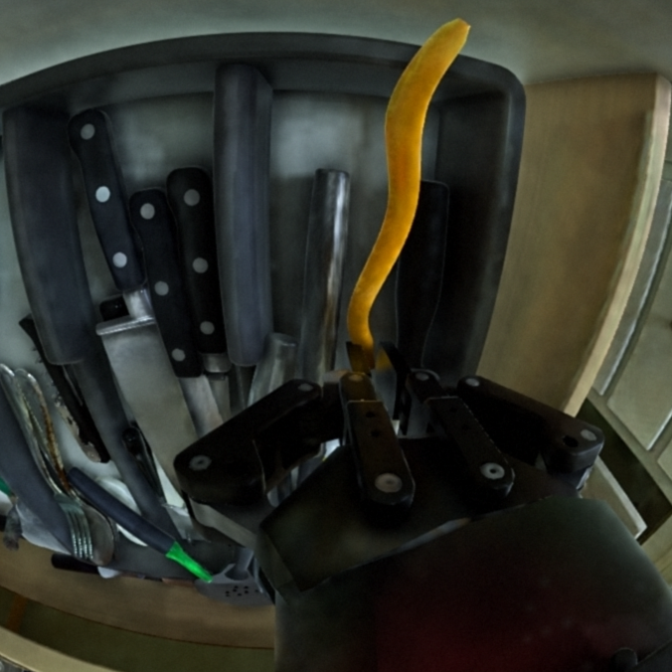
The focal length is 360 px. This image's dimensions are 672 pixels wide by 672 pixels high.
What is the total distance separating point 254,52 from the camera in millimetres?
95

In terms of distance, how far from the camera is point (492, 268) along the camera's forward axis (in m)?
0.15

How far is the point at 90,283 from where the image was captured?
0.569 feet

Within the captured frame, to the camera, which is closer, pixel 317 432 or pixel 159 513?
pixel 317 432

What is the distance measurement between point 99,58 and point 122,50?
0.033 ft

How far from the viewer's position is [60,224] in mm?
140

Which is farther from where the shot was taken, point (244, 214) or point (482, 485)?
point (244, 214)

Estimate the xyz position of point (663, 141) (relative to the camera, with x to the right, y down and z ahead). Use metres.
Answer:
(0.120, -0.070, 0.077)

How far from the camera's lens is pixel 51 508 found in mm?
234

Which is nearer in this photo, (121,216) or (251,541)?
(251,541)

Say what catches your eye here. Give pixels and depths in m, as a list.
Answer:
- kitchen drawer (653,379): 0.463 m
- metal utensil (324,336): 0.176 m
- knife (148,365): 0.185 m
- spoon (104,549): 0.261 m

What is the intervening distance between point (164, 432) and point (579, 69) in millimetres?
292

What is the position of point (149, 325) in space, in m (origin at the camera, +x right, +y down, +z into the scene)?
(-0.103, -0.006, 0.179)

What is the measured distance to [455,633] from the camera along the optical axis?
27mm

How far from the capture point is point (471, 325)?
163mm

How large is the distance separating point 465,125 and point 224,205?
11.1 cm

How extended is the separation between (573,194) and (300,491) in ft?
0.52

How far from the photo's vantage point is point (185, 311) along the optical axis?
0.564 ft
